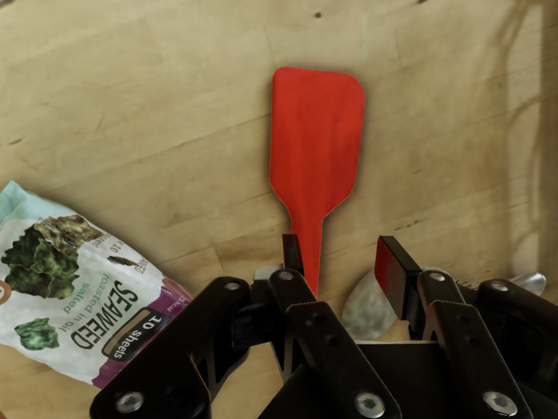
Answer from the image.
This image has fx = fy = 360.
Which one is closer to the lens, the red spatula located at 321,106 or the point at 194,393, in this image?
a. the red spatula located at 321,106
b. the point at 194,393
b.
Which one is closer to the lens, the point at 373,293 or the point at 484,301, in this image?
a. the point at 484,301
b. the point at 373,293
a.
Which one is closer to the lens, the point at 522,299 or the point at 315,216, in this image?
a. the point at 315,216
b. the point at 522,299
b.
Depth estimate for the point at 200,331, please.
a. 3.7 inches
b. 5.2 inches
a.
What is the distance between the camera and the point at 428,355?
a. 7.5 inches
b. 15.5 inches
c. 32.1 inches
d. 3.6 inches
d.
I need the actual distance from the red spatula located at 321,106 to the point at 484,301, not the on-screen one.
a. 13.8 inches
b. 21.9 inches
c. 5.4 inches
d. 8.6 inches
c.
